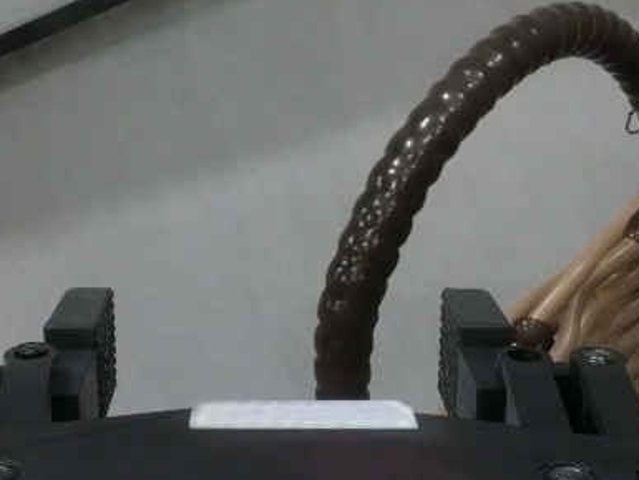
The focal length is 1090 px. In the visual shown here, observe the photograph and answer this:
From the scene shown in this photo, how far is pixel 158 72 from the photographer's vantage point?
60.9cm

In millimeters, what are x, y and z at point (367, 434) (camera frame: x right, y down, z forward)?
(5, 22, 122)

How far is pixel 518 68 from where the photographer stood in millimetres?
212

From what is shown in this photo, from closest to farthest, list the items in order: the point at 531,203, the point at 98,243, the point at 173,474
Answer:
the point at 173,474
the point at 531,203
the point at 98,243

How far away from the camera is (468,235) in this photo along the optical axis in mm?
628

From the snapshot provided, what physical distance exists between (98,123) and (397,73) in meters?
0.180

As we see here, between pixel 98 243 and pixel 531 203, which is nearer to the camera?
pixel 531 203

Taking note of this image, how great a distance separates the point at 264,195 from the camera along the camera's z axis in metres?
0.639

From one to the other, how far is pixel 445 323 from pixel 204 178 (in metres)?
0.473

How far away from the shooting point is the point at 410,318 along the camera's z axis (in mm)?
666

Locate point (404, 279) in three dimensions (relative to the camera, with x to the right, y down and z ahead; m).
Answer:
(0.050, 0.024, 0.652)

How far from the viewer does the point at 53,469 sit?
0.113 metres

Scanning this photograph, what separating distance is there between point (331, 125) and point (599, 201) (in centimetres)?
15.3

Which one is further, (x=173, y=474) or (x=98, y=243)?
(x=98, y=243)

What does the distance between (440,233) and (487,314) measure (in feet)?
1.521

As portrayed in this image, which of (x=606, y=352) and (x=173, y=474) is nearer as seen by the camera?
(x=173, y=474)

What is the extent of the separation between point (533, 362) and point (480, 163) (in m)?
0.458

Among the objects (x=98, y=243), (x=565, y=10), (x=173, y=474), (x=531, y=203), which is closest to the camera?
(x=173, y=474)

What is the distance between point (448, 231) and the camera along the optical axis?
2.064 feet

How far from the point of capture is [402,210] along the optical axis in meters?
0.201

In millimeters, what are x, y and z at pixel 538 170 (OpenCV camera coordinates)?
(119, -38, 598)

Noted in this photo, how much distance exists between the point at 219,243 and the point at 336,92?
0.128 m

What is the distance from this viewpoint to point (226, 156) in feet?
2.068
